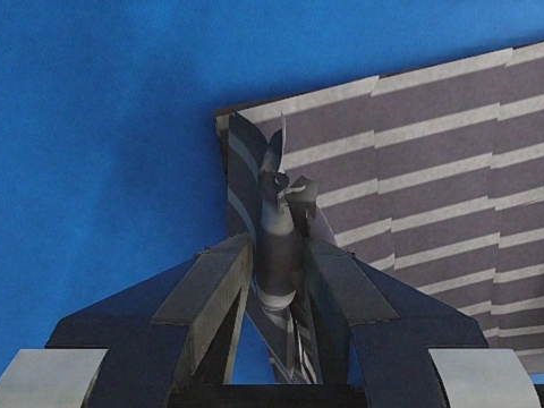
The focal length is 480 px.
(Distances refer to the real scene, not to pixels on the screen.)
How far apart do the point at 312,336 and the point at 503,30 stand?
6.75 inches

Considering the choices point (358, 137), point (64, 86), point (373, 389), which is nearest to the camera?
point (373, 389)

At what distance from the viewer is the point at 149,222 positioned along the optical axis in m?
0.24

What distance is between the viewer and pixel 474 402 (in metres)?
0.07

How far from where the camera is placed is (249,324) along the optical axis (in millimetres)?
286

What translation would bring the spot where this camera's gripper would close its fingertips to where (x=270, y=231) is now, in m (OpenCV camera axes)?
(-0.002, -0.004, -0.017)

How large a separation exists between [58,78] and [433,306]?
0.17 metres

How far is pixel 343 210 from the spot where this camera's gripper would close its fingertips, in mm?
87

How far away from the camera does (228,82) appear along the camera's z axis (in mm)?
209

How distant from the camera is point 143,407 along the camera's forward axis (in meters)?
0.07

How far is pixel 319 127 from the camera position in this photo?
0.706ft

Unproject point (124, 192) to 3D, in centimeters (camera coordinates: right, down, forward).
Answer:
(-6.9, -0.6, 22.8)

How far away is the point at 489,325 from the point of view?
0.31 meters

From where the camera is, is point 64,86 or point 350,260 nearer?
point 350,260

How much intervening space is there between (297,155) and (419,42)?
0.245 ft

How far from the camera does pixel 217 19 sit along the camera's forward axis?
19.5 centimetres

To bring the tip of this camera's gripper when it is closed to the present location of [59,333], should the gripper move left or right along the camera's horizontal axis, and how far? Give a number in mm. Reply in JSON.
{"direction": "left", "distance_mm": 38}

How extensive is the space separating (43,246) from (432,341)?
0.675ft

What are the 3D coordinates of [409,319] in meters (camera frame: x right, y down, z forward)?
(0.025, 0.021, 0.087)

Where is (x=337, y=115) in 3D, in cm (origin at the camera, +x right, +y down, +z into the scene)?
(2.9, -4.0, 21.5)

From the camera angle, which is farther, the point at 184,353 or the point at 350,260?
the point at 350,260

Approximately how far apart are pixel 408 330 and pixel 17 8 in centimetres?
18.0

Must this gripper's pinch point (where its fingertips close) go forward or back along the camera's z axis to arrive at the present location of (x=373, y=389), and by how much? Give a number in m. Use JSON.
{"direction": "back", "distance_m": 0.089}

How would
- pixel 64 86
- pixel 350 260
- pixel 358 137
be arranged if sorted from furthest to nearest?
pixel 358 137, pixel 64 86, pixel 350 260

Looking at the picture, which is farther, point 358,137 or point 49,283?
point 49,283

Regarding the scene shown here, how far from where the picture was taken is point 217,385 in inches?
3.39
